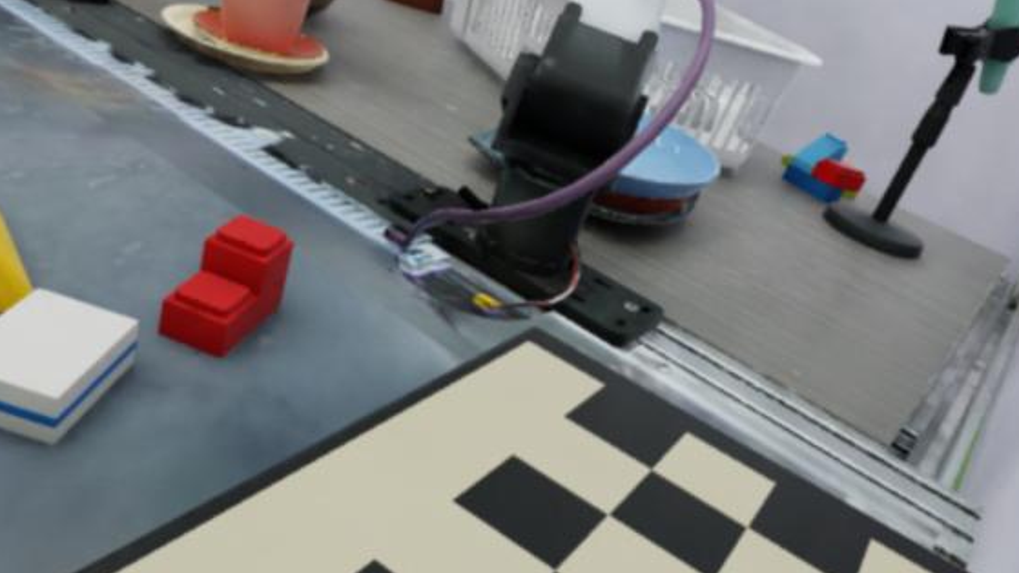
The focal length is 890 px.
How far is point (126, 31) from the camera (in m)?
0.78
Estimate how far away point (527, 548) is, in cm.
16.7
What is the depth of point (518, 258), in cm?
57.2
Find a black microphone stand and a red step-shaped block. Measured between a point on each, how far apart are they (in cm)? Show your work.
Black microphone stand: at (879, 232), depth ≈ 93.8 cm
Red step-shaped block: at (219, 316), depth ≈ 40.0 cm
Offset in the image plane ≈ 54.0 cm
Depth offset = 93.8 − 40.0 = 53.8 cm
Total distance = √(offset in the image plane² + depth offset²) = √(54.0² + 53.8²) = 76.2 cm
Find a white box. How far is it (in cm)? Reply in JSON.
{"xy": [35, 367], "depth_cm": 32.8}
